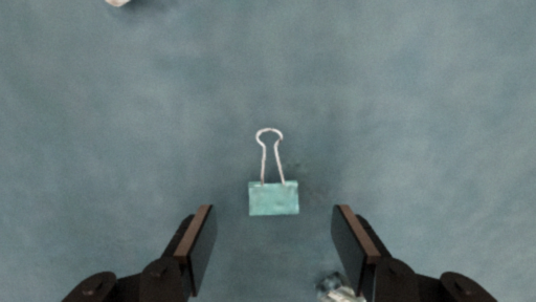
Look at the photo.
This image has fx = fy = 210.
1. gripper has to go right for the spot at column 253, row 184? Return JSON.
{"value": false}
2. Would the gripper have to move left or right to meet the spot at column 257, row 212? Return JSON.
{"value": "left"}
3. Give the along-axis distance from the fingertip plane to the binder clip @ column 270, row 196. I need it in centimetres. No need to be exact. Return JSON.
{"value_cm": 2}
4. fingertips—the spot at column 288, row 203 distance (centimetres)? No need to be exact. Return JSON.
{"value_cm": 2}
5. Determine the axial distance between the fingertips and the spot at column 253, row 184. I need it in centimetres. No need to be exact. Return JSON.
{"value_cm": 2}
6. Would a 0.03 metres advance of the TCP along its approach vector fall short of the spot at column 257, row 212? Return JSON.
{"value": false}
